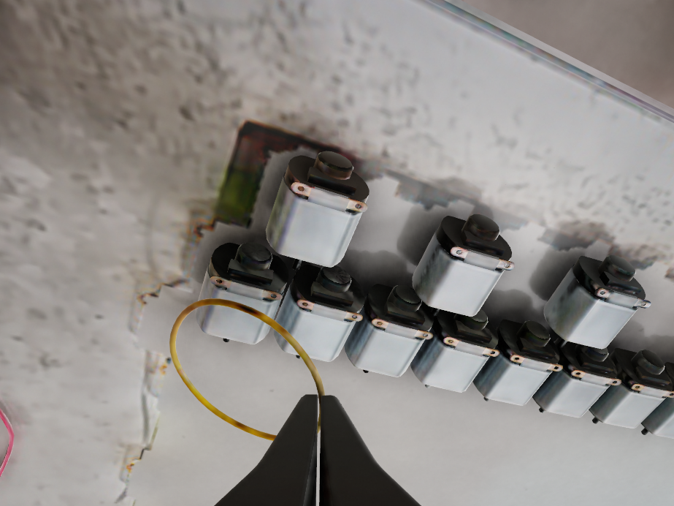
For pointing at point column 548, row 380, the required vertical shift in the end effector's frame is down.
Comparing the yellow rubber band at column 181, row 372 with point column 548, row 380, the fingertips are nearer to the yellow rubber band at column 181, row 372.
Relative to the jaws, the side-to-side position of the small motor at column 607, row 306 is 0.073 m right.
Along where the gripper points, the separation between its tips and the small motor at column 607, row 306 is 0.025 m.
